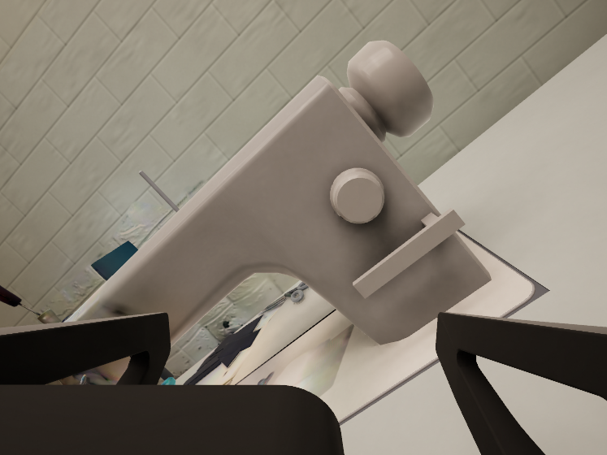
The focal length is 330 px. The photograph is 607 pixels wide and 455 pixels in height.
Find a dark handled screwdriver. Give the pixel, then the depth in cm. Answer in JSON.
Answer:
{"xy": [8, 300], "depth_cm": 36.1}

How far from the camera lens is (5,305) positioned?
0.777 m

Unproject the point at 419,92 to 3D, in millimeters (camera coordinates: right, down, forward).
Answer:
(86, -101, 242)

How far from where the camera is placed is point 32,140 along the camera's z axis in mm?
668

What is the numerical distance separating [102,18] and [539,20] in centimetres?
77.0

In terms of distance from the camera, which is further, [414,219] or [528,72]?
[528,72]

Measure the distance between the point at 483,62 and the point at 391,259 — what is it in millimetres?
519

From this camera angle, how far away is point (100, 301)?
311 millimetres

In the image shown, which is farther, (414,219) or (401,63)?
(414,219)

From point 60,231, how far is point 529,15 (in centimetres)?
99.5

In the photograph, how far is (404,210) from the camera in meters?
0.259

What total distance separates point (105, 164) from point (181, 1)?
345 mm

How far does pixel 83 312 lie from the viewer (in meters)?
0.323

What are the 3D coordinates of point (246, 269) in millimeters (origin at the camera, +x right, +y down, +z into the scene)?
(-51, 38, 294)

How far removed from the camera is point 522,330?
69mm

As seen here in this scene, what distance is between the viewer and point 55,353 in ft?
0.201

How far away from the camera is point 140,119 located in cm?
64.0

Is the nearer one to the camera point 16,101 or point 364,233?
point 364,233
